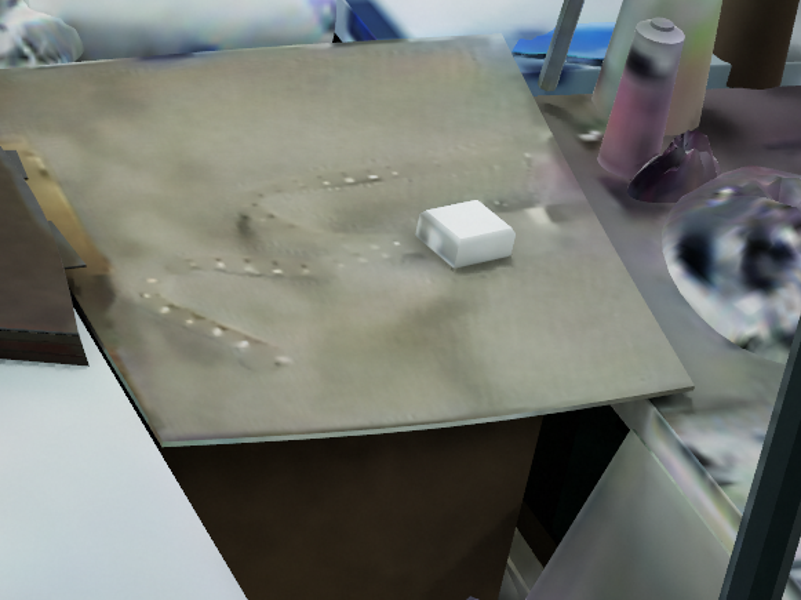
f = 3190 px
Operator: The small white block at (461, 225) width?
a: 0.03 m b: 0.06 m
Robot: b
Operator: Can you estimate how far the small white block at (461, 225) is from the beige board at (262, 163)?
a: 0.17 m b: 0.09 m c: 0.03 m d: 0.05 m
Robot: a
